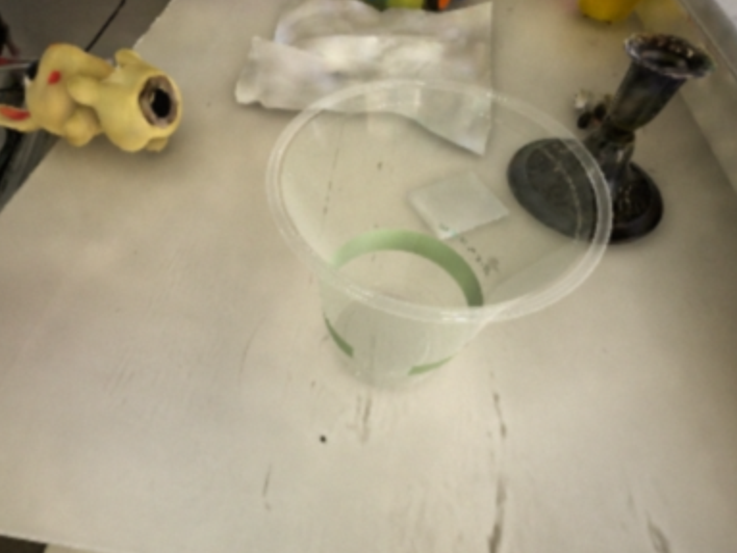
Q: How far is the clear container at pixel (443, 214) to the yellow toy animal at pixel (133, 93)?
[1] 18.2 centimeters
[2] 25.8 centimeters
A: 1
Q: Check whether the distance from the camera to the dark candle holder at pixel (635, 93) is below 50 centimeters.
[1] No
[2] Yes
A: 2
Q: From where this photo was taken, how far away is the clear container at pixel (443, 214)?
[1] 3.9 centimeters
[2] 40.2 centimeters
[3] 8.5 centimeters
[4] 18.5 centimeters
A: 4
